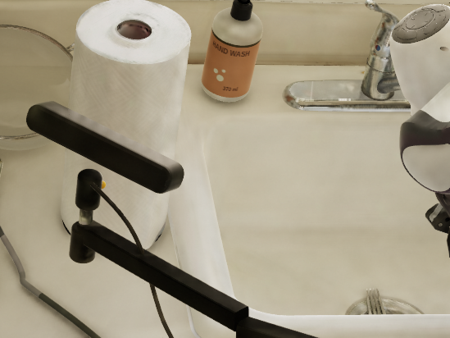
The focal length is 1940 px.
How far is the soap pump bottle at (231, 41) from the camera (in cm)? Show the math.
Physical size ≈ 6.6 cm
Opposite edges: (209, 36), (258, 47)
Size in pixels = √((258 - 209)² + (47 - 36)²) = 50 px
Depth = focal length · physical size / size in pixels = 1940 · 6.6 / 50 = 256.1 cm
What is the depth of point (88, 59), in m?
2.19
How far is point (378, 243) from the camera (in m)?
2.71
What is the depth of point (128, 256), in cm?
195.6
